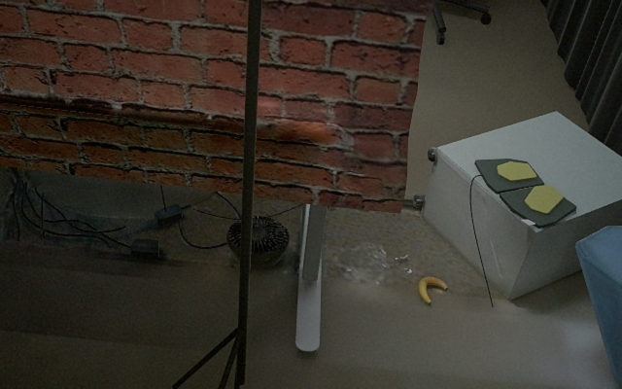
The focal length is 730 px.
Prompt: Compute the depth of the toy banana located at (431, 280) in camera coordinates.
Response: 2.41 metres

Prompt: The spot at pixel (595, 174) — depth?
Response: 2.42 metres

Prompt: From the camera, how far is the spot at pixel (584, 181)?
Response: 2.39 metres

Prompt: what depth is the spot at pixel (511, 360) at
Response: 2.22 metres

Prompt: How much distance separates the camera from the spot at pixel (148, 327)?
Response: 2.20 metres

Prompt: What distance is there between the toy banana located at (431, 280) and the spot at pixel (511, 360)?
Response: 0.36 metres

Prompt: If you stretched a string from the spot at pixel (444, 316) straight to the spot at pixel (442, 120), how long would it be?
Response: 1.08 metres

Prompt: If you measured straight from the spot at pixel (148, 327) to the spot at pixel (584, 181) with a ruler, what would you get?
Response: 1.46 metres

